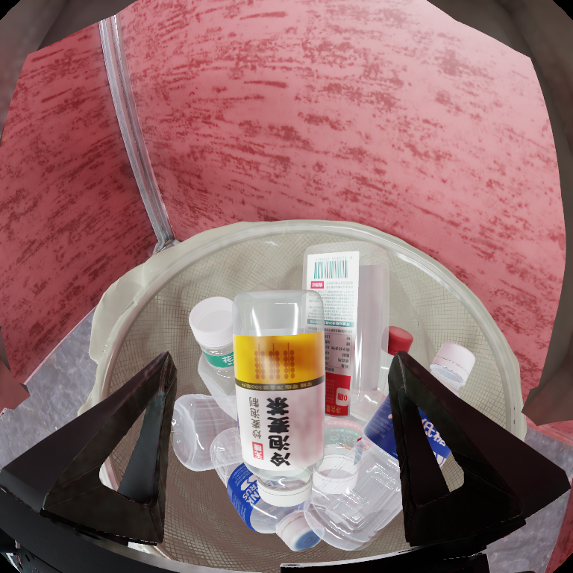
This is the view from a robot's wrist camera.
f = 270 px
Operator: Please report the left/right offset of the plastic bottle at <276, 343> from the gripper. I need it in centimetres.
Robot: Left: 0.4 cm
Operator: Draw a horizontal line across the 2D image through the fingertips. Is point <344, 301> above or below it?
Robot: Above
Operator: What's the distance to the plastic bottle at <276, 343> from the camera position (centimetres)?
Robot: 13.8 cm
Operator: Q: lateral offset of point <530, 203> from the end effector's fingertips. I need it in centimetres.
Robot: Right: 23.5 cm
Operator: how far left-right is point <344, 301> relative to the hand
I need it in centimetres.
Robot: Right: 3.9 cm
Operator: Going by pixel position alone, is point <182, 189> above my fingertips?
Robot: Yes
